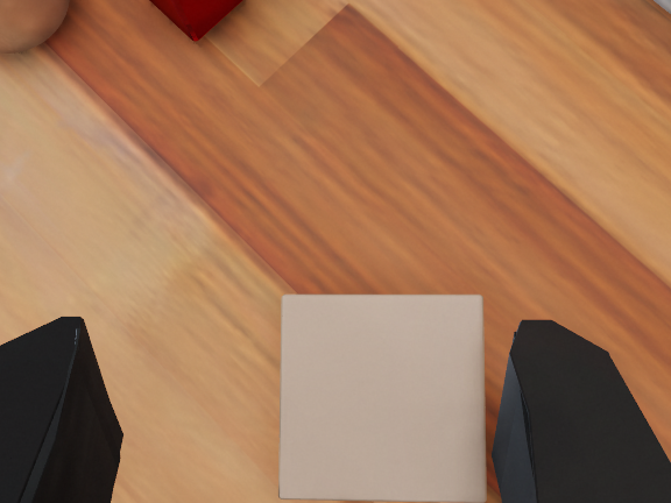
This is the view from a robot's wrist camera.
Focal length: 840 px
How much farther from the camera is pixel (x=304, y=94) than pixel (x=59, y=396)? In inches, please. 4 inches
Distance of pixel (x=56, y=365) relative to pixel (x=266, y=113)? In inches, please. 4 inches
Now find how far pixel (x=149, y=70) is from pixel (x=551, y=491). In inches, please. 6 inches
What's the distance from my viewpoint to pixel (x=56, y=365)? In inches, please. 4 inches
Distance from pixel (x=411, y=369) to pixel (x=304, y=94)? In inches, please. 4 inches
how much further back is pixel (x=266, y=113) compared to pixel (x=551, y=491)
In inches, please. 5 inches
